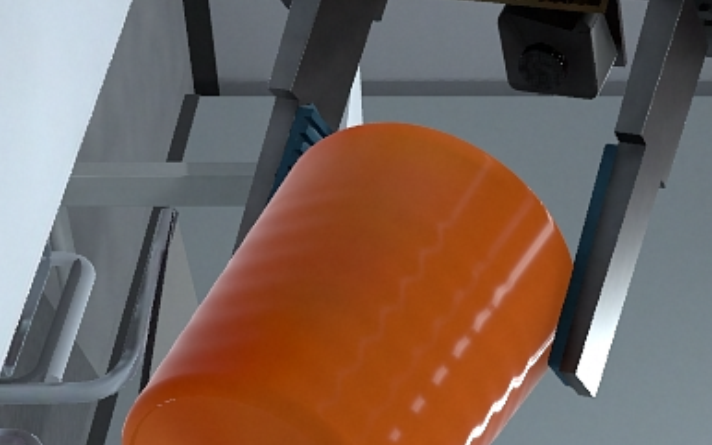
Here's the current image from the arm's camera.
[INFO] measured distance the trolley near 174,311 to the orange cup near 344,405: 1415 millimetres.
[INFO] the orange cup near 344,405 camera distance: 269 millimetres.
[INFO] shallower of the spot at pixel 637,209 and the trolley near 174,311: The spot at pixel 637,209.
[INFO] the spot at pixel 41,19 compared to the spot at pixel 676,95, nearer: The spot at pixel 676,95.
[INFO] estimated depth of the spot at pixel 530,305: 308 millimetres.
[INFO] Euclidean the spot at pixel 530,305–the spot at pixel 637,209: 37 millimetres.
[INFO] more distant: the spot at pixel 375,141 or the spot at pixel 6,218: The spot at pixel 6,218.
